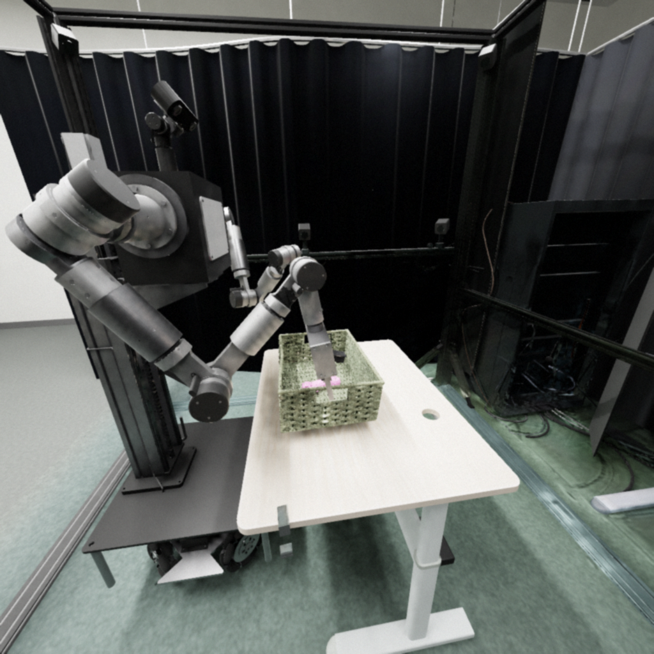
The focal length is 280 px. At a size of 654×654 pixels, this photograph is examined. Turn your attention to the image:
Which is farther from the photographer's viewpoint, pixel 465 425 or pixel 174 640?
pixel 174 640

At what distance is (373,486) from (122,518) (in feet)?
2.57

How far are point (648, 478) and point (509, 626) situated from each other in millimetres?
1076

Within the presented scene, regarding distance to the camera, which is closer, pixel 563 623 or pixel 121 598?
pixel 563 623

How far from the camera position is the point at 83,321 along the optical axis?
0.73m

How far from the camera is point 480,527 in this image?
1.10 m

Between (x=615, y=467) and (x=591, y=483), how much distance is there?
0.700 ft

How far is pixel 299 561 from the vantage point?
100.5 centimetres

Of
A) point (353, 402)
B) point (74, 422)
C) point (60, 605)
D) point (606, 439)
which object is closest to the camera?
point (353, 402)

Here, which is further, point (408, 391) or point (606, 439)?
point (606, 439)

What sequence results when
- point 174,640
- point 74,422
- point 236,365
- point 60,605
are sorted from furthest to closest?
1. point 74,422
2. point 60,605
3. point 174,640
4. point 236,365

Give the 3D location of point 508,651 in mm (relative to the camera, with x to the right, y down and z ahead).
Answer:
(514, 923, 784)

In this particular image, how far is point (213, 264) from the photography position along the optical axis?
2.277 feet

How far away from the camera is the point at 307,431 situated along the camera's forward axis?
0.75 m

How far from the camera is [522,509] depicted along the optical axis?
116.6 cm

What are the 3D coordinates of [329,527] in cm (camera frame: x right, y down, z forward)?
(0.9, 80.8, 111.5)

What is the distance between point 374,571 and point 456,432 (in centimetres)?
65.1

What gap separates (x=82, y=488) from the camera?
130.2 centimetres

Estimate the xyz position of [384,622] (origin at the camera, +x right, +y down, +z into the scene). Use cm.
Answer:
(17.5, 90.7, 84.7)

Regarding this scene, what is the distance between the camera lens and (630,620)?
840mm

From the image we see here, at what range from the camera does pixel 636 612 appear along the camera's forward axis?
857 mm

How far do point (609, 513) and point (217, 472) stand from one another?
5.198 feet

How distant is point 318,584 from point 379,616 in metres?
0.21
